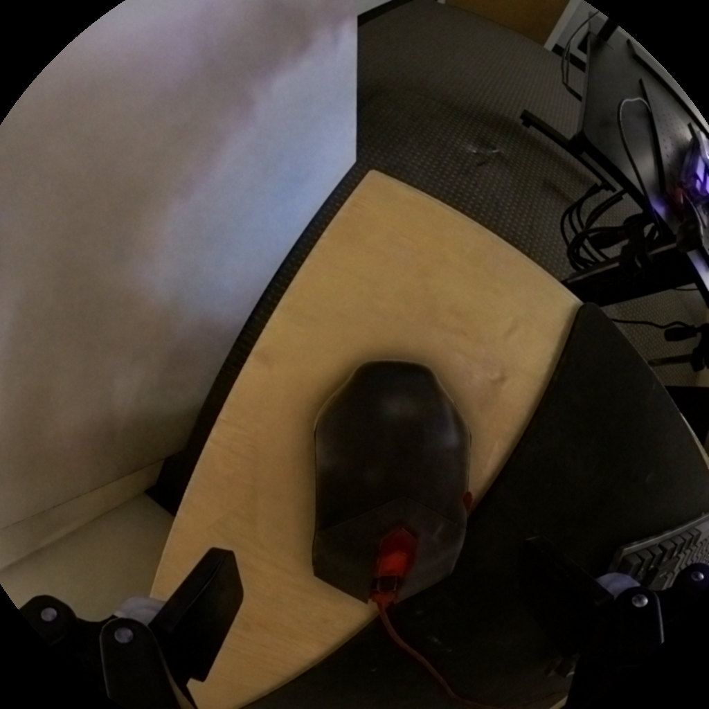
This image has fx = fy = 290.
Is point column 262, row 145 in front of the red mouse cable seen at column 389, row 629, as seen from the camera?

nope

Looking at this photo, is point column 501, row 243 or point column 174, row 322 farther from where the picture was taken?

point column 174, row 322

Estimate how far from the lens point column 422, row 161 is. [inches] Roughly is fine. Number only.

37

